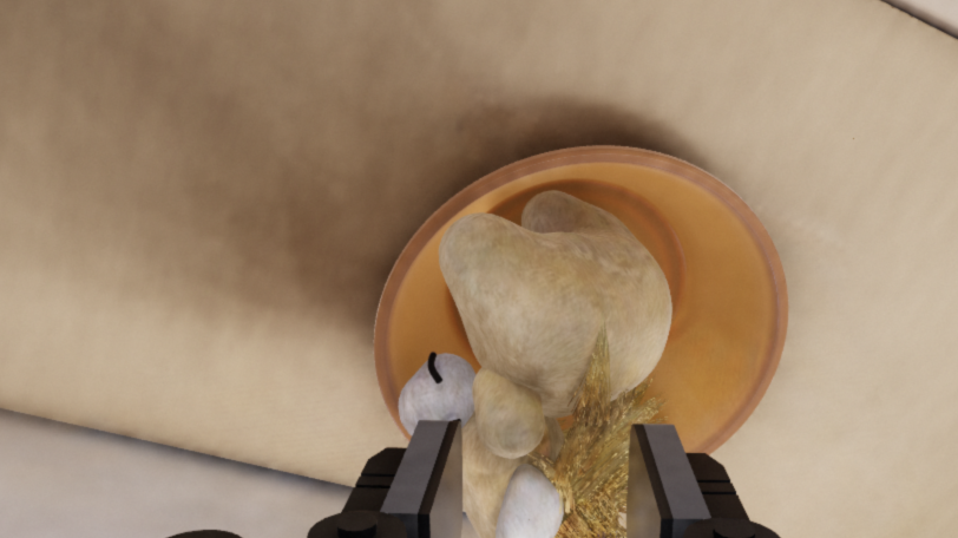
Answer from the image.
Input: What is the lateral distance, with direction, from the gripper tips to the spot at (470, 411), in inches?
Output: left 0.6 inches
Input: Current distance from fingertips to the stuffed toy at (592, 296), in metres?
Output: 0.033 metres
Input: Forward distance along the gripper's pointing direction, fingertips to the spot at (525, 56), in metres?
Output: 0.045 metres
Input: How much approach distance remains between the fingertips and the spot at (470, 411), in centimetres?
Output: 2.5 centimetres
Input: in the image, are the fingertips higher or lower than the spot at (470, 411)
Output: lower
